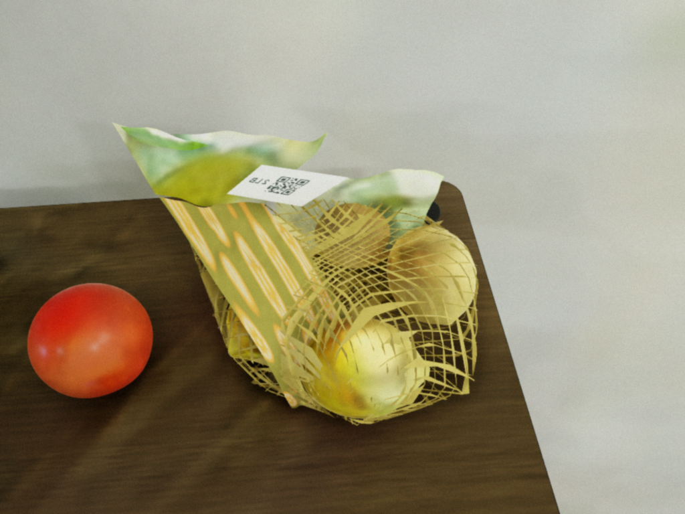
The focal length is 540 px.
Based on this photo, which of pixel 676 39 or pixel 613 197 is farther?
pixel 613 197

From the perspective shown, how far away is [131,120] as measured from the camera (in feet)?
1.594

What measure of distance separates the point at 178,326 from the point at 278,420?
9.0 centimetres

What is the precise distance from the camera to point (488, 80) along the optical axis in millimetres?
474

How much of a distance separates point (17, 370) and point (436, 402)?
0.792 feet

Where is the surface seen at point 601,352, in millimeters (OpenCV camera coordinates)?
(383, 141, 799)

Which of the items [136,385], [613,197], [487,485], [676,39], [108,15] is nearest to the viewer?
[487,485]

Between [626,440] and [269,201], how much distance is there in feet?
3.225

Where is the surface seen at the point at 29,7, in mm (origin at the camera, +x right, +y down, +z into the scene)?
(-239, -191, 412)

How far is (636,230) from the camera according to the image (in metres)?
0.617

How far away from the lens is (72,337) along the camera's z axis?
26.2 centimetres

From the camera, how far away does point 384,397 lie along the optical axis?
0.255 metres

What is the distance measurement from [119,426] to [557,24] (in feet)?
1.426

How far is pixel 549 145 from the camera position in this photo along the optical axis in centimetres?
52.7

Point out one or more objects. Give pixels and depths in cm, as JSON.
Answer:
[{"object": "round red fruit", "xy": [79, 326], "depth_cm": 26.4}]

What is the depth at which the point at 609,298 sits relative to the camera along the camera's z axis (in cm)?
70.7

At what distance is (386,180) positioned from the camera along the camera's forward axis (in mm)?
317

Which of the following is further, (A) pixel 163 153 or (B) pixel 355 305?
(A) pixel 163 153
